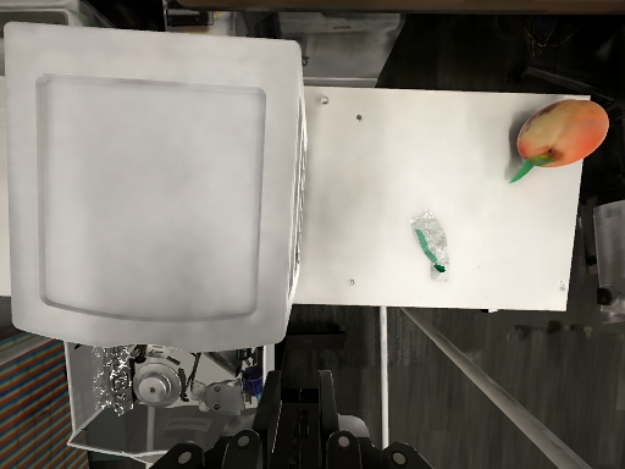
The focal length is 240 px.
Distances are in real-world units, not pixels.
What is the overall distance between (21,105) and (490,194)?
1.506ft

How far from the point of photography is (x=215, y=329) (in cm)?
15.7

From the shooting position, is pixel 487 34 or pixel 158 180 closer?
pixel 158 180

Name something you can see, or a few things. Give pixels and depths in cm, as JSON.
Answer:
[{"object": "crumpled plastic wrapper", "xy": [427, 230], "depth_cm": 31.6}, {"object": "pulley", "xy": [156, 381], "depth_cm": 20.9}, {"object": "peach", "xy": [581, 133], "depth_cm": 25.1}]

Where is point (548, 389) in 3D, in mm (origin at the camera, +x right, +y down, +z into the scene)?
(1236, 808, 1243)

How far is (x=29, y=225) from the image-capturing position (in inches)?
5.93

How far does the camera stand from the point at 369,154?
0.320 metres

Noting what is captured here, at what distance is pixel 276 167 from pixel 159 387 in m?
0.218

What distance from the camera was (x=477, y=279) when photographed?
1.097 ft

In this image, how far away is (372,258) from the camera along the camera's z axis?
33.2 cm

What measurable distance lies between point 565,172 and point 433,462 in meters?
1.635

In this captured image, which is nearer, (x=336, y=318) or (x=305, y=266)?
(x=305, y=266)

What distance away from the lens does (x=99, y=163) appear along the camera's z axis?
15.1 cm

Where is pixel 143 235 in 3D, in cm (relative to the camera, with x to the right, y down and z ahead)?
(-11.0, 0.0, 15.4)

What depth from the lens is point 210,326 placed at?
157 mm

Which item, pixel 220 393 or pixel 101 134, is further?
pixel 220 393

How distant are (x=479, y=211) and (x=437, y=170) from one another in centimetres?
8.2

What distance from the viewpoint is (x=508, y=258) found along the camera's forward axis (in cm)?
33.2
